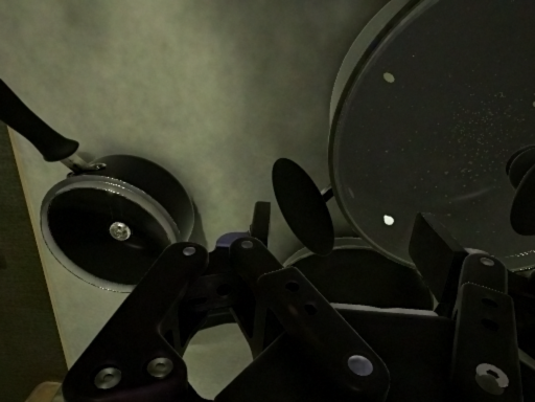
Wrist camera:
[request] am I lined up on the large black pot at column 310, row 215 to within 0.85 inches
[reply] no
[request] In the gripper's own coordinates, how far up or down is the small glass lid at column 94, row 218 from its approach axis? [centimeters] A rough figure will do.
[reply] down 9 centimeters
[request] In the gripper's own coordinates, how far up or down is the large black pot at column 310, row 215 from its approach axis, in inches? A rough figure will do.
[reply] down 2 inches
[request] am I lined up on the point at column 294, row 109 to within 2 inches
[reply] yes
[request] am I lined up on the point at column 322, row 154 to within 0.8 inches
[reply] no
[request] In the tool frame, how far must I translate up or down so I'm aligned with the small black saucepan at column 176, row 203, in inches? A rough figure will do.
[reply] down 3 inches
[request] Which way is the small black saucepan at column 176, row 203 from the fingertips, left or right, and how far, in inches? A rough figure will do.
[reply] left 5 inches
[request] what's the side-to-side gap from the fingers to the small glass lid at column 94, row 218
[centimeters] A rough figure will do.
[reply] left 23 centimeters
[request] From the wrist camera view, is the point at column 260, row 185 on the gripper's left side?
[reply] yes
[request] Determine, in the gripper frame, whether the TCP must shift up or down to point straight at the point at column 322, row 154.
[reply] down
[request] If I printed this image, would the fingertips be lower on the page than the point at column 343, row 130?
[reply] yes
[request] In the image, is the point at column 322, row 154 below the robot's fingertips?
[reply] no
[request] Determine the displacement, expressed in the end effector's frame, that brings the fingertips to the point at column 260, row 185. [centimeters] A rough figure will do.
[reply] left 5 centimeters, down 7 centimeters, forward 22 centimeters
